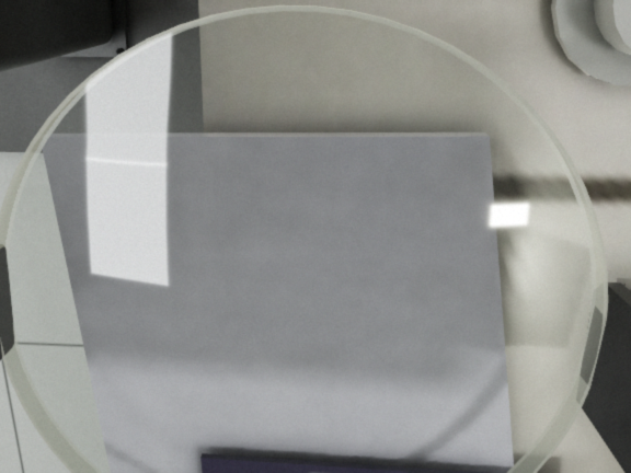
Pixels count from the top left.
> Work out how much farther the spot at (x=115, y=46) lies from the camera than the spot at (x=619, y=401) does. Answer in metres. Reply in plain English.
The spot at (x=115, y=46) sits 0.803 m further back.
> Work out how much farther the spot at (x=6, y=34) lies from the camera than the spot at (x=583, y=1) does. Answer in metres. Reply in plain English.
The spot at (x=6, y=34) sits 0.500 m further back.
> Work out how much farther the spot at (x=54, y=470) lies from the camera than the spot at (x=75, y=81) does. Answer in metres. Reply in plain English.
The spot at (x=54, y=470) sits 0.326 m further back.
